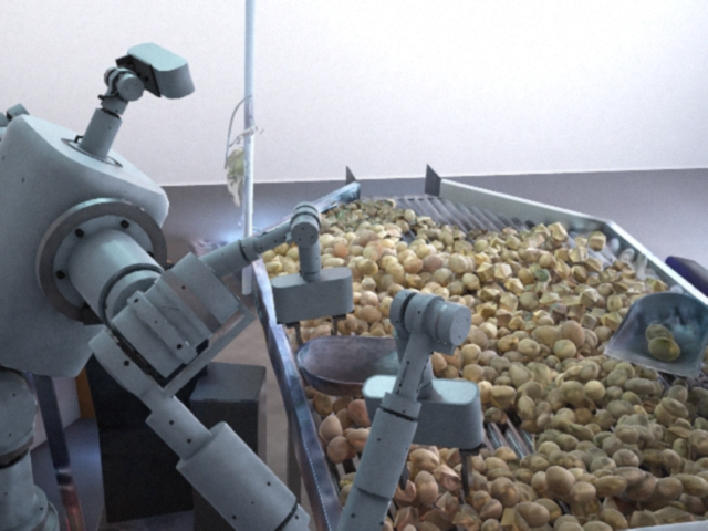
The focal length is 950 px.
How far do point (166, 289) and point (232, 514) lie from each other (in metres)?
0.259

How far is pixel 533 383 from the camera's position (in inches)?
71.33

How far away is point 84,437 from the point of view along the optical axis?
316.2 cm

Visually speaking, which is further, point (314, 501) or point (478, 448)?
point (314, 501)

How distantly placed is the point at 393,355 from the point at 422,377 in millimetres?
688

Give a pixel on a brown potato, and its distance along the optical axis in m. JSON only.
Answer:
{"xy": [550, 336], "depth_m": 1.922}

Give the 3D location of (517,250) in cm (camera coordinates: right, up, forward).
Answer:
(40.4, 3.7, 234.2)

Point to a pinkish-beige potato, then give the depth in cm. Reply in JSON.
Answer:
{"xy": [574, 331], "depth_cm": 191.3}

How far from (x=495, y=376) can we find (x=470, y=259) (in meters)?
0.429

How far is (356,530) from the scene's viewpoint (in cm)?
113.9

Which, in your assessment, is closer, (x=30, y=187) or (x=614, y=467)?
(x=30, y=187)

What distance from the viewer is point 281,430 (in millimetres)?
3243

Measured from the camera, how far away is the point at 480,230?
2.577 meters

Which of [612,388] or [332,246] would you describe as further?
[332,246]

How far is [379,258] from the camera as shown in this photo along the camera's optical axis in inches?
89.84

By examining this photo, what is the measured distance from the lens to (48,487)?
2.917 m

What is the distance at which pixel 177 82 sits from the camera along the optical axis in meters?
1.273

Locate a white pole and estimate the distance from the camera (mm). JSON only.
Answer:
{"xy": [250, 70], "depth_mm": 1992}

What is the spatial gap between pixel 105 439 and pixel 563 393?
1256mm

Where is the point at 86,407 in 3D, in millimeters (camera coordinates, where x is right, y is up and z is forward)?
(-914, -486, 3235)
